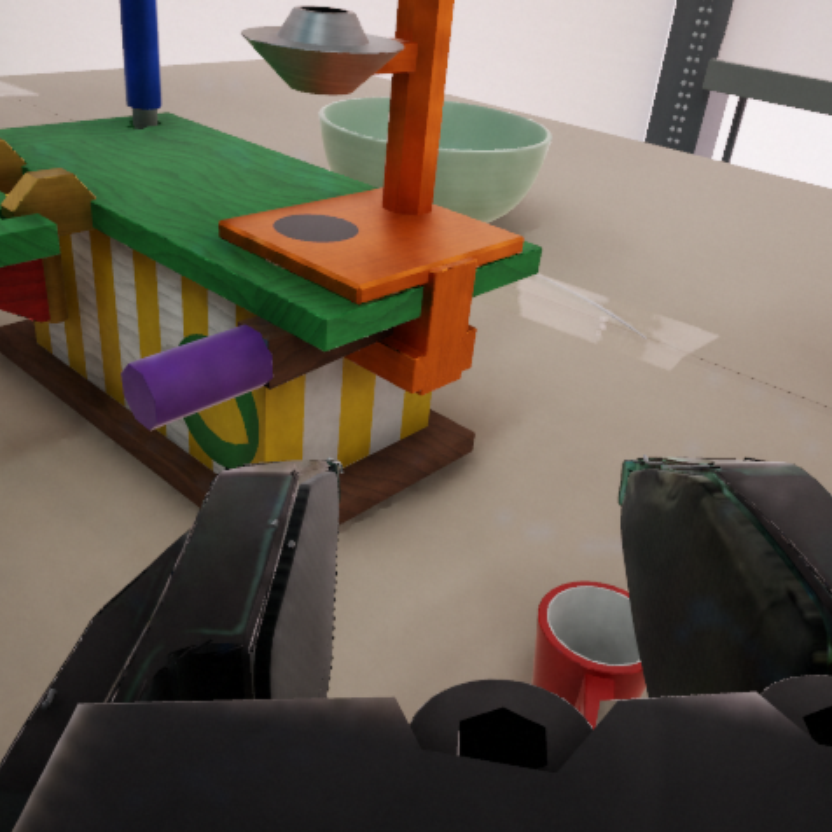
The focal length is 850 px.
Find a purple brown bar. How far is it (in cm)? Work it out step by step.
Location: (249, 360)
Edges: (242, 320), (268, 387)
Span in pixels = sqrt((268 - 242)**2 + (387 - 320)**2) = 72 px
True span ~ 1.7 cm
Distance from the camera = focal length * true span / span in pixels = 850 * 1.7 / 72 = 20.1 cm
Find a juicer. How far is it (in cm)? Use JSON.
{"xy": [420, 359], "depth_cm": 21.2}
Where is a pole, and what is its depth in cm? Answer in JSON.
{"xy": [144, 65], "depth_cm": 30.3}
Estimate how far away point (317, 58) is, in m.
0.18
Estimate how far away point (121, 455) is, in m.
0.27
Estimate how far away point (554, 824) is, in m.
0.02
